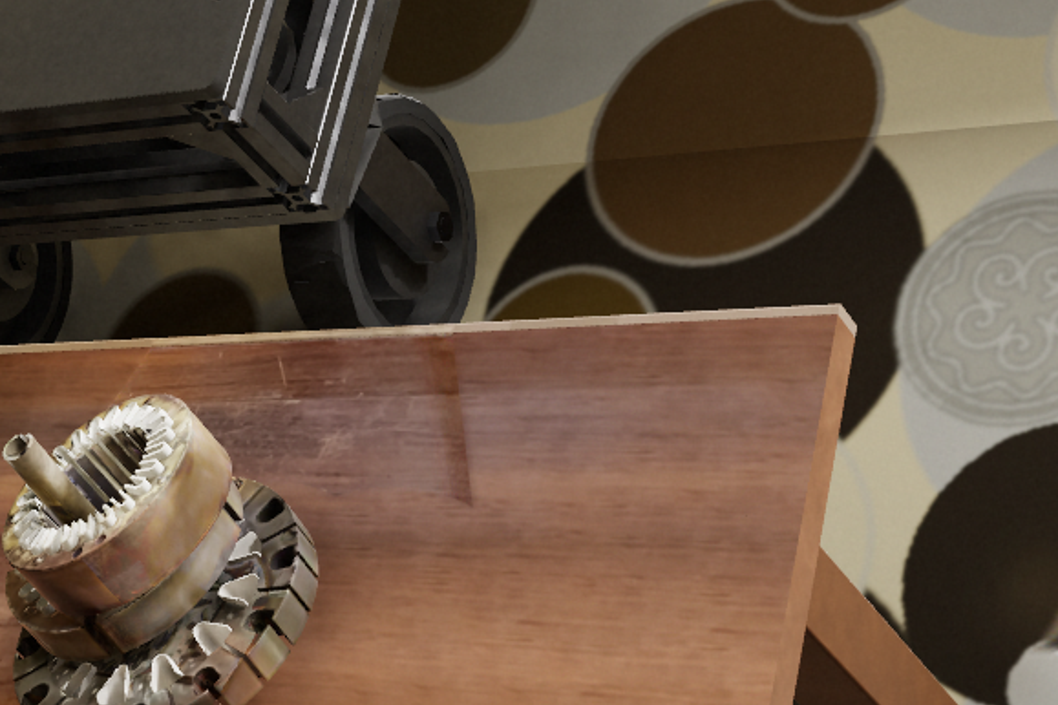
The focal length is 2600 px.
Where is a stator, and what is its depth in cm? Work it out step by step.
Position in the image: (116, 570)
Edge pixels: (34, 588), (200, 422)
Apparent span = √((200 - 34)² + (588 - 422)²) = 235 px
Actual span ≈ 9.2 cm
Distance = focal length × actual span / apparent span = 2600 × 9.2 / 235 = 101.8 cm
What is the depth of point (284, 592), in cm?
102.9
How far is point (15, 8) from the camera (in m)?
1.438
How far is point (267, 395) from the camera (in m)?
1.136
